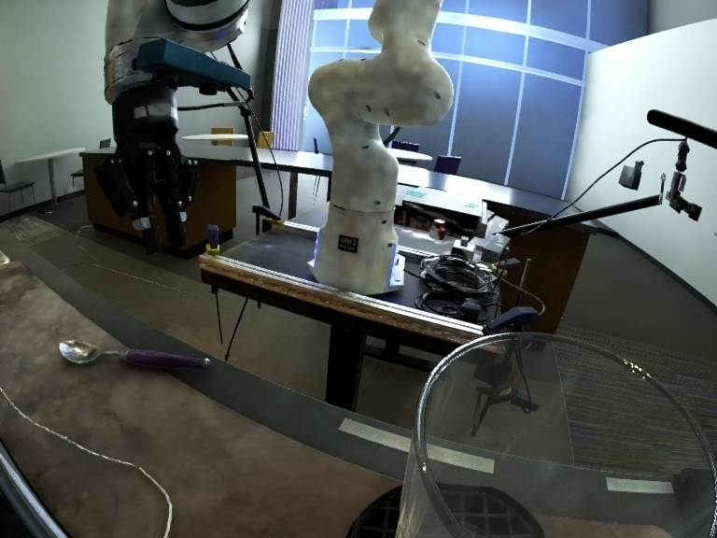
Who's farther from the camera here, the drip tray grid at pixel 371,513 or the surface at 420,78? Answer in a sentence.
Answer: Comparing the surface at 420,78 and the drip tray grid at pixel 371,513, the more distant object is the surface at 420,78.
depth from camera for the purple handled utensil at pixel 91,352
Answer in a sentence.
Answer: From where the picture was taken, the purple handled utensil at pixel 91,352 is about 27 cm away.
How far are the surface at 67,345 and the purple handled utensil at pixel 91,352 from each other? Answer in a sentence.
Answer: A string stretched from the surface at 67,345 to the purple handled utensil at pixel 91,352 would measure 3 cm.
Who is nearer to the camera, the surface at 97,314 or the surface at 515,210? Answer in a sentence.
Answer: The surface at 97,314 and the surface at 515,210 differ in depth, and the closer of them is the surface at 97,314.
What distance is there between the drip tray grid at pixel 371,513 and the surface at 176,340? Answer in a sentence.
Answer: The Euclidean distance from the drip tray grid at pixel 371,513 to the surface at 176,340 measures 27 cm.
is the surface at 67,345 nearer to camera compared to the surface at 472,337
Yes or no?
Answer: yes
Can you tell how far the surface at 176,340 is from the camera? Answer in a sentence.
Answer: From where the picture was taken, the surface at 176,340 is about 33 cm away.
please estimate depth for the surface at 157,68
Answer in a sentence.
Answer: The camera is separated from the surface at 157,68 by 24 cm.
